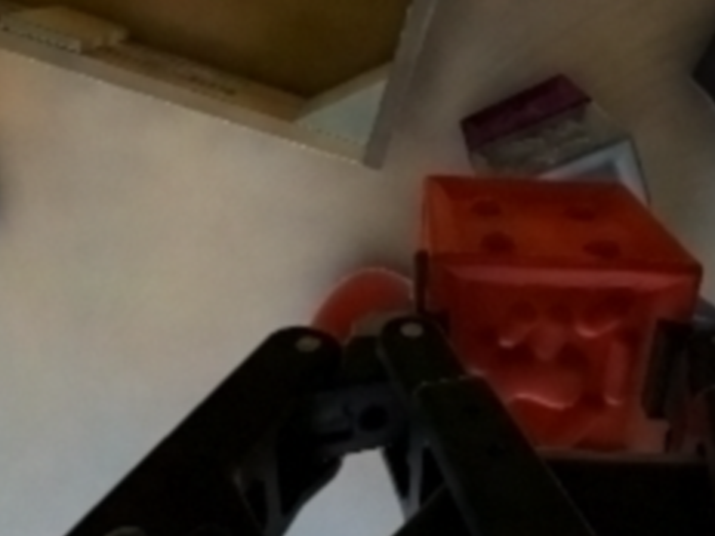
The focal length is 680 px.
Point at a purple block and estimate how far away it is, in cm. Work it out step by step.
Pixel: (547, 97)
Edges: (462, 134), (578, 86)
Apparent size = √((578 − 462)² + (134 − 86)²) = 126 px
Actual size ≈ 5.4 cm
Distance from the camera = focal length × actual size ÷ apparent size = 680 × 5.4 ÷ 126 = 29.1 cm
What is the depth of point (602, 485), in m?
0.092
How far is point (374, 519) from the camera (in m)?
0.430
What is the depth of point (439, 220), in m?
0.148
